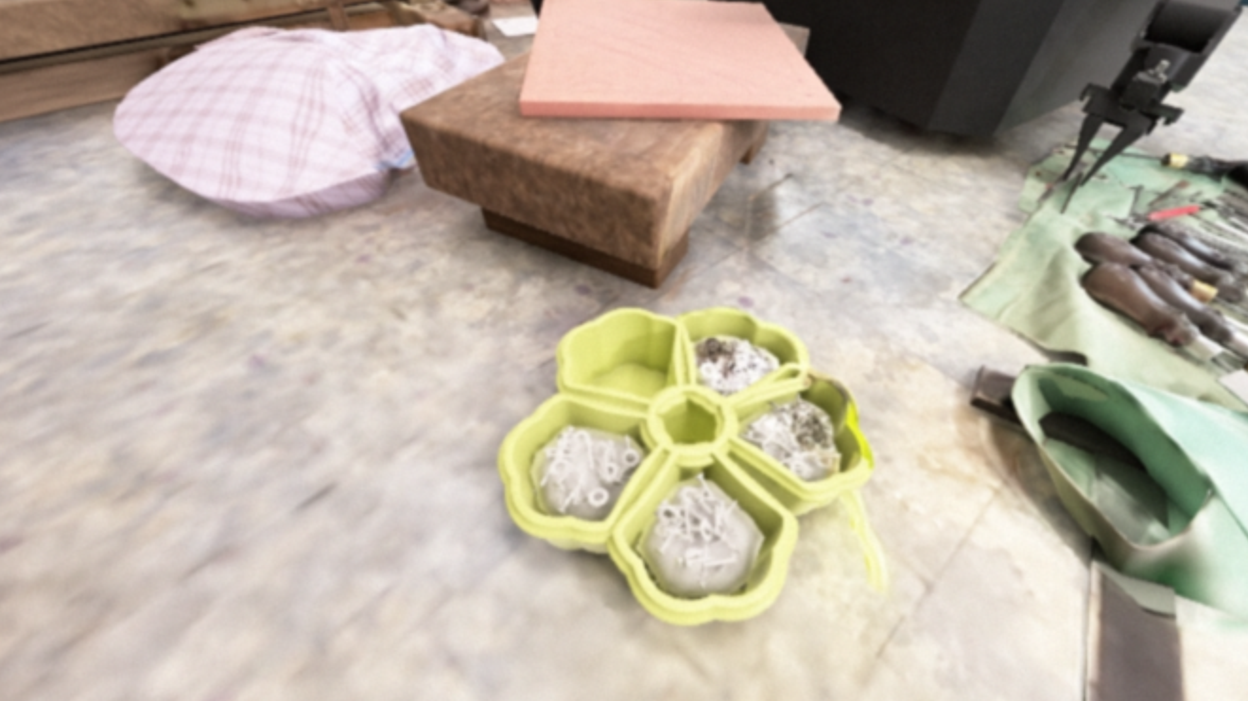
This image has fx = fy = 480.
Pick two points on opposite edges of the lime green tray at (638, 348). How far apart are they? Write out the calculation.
Physical size ≈ 18.3 cm
Edges: (557, 365), (797, 523)
Size in pixels = √((797 - 557)² + (523 - 365)²) = 287 px
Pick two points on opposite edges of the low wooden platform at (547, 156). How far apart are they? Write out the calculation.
Physical size ≈ 26.3 cm
Edges: (399, 113), (706, 203)
Size in pixels = √((706 - 399)² + (203 - 113)²) = 320 px
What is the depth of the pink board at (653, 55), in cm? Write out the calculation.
Physical size ≈ 27.3 cm
Edges: (531, 54), (803, 58)
Size in pixels = √((803 - 531)² + (58 - 54)²) = 272 px
Depth = focal length × physical size / size in pixels = 480 × 27.3 / 272 = 48.2 cm
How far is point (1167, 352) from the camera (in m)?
0.441
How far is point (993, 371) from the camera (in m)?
0.406
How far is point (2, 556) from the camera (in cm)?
28.5
